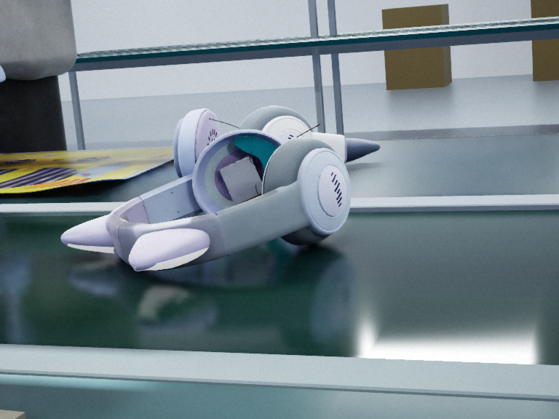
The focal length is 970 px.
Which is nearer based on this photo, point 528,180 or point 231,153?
point 231,153

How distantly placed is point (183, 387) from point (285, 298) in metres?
0.167

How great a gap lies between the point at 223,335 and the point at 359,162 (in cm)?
60.9

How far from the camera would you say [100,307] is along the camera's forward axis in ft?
2.217

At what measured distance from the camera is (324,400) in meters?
0.473

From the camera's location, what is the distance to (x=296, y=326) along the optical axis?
600 mm

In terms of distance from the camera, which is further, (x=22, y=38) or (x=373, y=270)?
(x=22, y=38)

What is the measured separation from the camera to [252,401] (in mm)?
480

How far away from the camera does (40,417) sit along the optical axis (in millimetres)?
481

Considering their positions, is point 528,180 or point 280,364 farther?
point 528,180

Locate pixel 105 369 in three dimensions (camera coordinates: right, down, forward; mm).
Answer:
(-97, 89, 535)

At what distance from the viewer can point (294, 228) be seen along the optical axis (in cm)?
75.8

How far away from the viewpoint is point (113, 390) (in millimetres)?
510

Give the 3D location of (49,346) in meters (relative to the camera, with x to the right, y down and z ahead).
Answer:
(-0.138, 0.083, 0.582)

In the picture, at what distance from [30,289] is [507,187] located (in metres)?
0.473

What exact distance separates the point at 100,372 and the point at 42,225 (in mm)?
475

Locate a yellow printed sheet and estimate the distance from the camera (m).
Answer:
[121, 161], 1.330 m

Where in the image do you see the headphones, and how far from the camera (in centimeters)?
(292,193), 75.4 centimeters

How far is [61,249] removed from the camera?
862 mm
